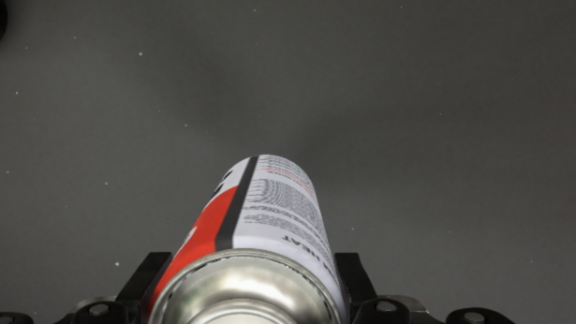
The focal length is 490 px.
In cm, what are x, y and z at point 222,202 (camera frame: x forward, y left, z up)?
(16.5, 2.2, -1.4)

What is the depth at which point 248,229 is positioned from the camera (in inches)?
5.03

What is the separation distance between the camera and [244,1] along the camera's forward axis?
321 mm

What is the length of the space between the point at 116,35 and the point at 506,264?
31.3 centimetres

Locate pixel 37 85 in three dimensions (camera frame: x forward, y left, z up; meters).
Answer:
(0.334, 0.171, 0.052)

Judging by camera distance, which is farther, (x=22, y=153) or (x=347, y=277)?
(x=22, y=153)

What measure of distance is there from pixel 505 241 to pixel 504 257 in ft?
0.038

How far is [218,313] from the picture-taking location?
0.358 ft

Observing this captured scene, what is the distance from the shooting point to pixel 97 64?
0.330 metres

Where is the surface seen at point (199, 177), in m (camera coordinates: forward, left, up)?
(0.342, 0.062, -0.011)

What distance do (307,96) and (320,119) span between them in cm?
1.8

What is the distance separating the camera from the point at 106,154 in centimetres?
34.0

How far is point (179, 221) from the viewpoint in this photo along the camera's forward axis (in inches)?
13.67

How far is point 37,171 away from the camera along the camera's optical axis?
0.344m

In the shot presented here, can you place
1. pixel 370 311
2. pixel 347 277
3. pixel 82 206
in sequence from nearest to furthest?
pixel 370 311 < pixel 347 277 < pixel 82 206

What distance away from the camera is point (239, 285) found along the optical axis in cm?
11.5

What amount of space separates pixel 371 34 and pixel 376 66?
0.022 meters

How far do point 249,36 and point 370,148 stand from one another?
0.111 meters

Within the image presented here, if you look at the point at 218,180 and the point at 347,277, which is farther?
the point at 218,180

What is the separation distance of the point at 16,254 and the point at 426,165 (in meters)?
0.300

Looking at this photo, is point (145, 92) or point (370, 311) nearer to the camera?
point (370, 311)

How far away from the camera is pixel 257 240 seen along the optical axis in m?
0.122

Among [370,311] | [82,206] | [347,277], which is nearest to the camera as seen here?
[370,311]
